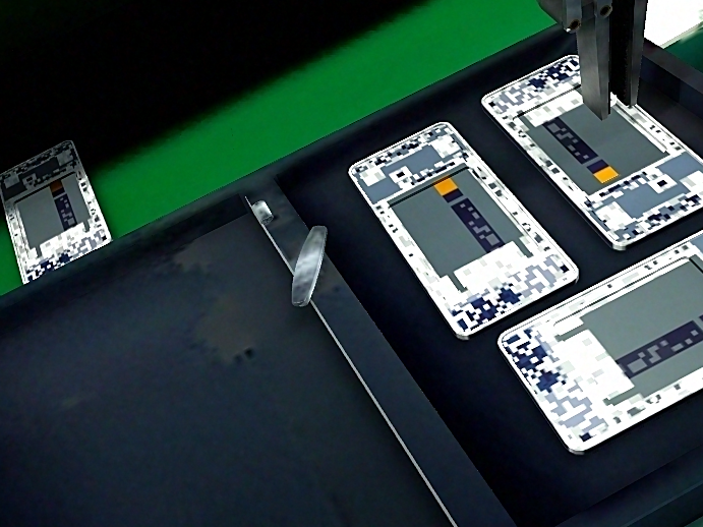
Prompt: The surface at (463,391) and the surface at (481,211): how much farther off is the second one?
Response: 0.071 meters

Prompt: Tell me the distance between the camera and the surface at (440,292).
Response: 0.453 meters

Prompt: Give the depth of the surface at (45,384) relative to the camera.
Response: 0.492 meters

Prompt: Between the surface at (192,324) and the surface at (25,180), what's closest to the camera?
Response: the surface at (192,324)

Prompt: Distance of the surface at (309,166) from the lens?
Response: 0.537 meters

